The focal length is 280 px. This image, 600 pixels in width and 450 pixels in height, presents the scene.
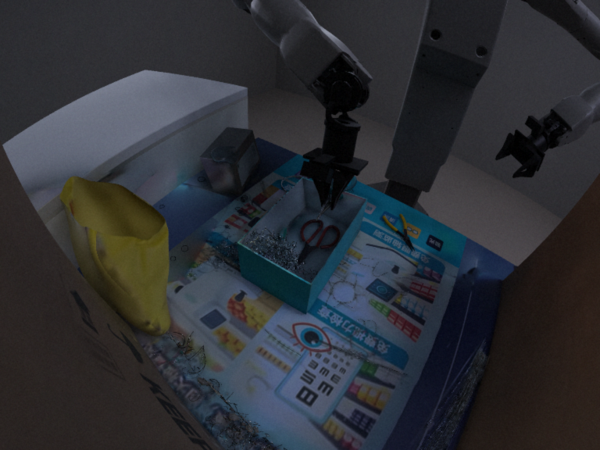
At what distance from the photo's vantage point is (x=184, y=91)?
80.5 cm

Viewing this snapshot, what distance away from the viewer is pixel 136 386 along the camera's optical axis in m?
0.24

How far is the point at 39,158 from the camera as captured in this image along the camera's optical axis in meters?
0.52

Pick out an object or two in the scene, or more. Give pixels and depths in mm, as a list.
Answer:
- yellow bag (105, 223): 513 mm
- red handled scissors (304, 255): 626 mm
- shiny grey blob (232, 157): 689 mm

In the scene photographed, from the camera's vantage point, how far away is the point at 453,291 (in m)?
0.60

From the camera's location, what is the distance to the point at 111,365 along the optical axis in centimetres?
21.5

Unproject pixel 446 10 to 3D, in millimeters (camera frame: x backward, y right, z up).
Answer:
(-462, 342, 500)

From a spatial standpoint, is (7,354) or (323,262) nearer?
(7,354)

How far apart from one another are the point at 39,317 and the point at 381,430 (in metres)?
0.50

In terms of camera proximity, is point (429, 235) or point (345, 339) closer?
point (345, 339)

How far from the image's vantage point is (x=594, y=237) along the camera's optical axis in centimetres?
30.1

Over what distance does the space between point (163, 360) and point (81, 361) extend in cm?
33.4

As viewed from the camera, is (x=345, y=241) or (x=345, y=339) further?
(x=345, y=241)

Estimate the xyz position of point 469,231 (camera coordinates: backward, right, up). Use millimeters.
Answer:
(-1833, 1251, -49)

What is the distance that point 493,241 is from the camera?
1.79 metres

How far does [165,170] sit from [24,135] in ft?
2.07

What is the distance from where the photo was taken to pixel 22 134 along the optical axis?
625 mm

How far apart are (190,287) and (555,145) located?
3.244 ft
